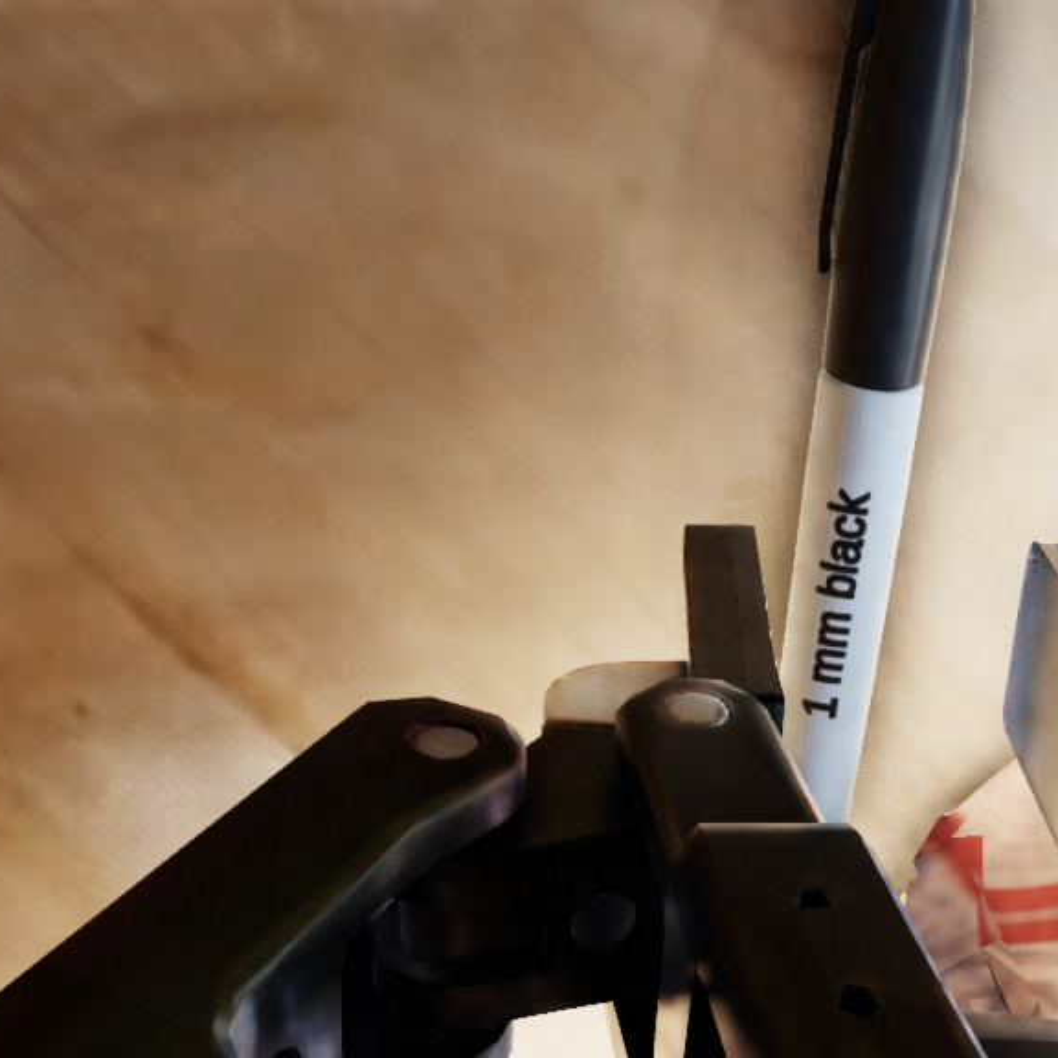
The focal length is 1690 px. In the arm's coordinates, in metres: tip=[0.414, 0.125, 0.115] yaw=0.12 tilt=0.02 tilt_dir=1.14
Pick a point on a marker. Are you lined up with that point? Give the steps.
Marker: pixel (823, 698)
Going straight down, the gripper lands at: (838, 519)
Offset right in the picture ≈ 0.000 m
Offset up in the picture ≈ -0.023 m
Picture right, in the arm's axes = (cos(yaw), sin(yaw)) = (cos(0.12), sin(0.12)) = (0.993, 0.120)
Picture up, in the arm's axes = (-sin(yaw), cos(yaw)) = (-0.120, 0.993)
Move = offset right × picture right + offset up × picture up = 0.000 × (0.993, 0.120) + (-0.023) × (-0.120, 0.993) = (0.003, -0.023) m
New position = tip + move = (0.414, 0.125) + (0.003, -0.023) = (0.417, 0.102) m
Length of the move = √(0.003² + (-0.023)²) = 0.023 m
Lined up (within 0.02 m)? 0.023 ≥ 0.02, so no
